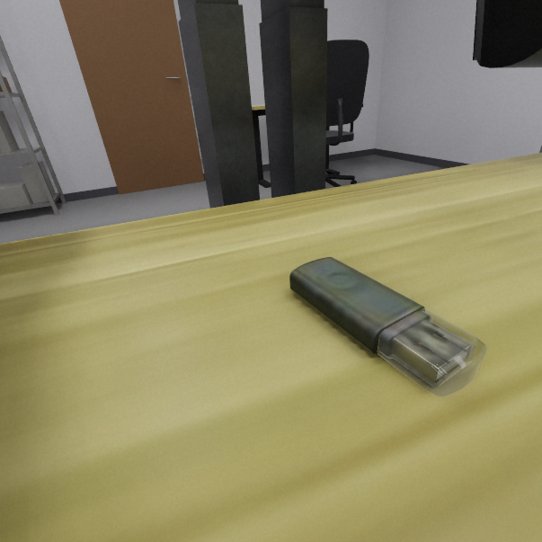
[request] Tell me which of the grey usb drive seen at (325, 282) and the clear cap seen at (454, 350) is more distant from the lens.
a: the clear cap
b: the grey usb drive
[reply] b
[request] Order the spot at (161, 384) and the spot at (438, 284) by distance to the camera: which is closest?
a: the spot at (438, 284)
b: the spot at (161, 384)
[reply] b
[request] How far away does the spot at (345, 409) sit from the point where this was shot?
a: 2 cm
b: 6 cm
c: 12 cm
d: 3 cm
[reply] b
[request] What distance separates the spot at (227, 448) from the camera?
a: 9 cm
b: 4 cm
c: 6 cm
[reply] c
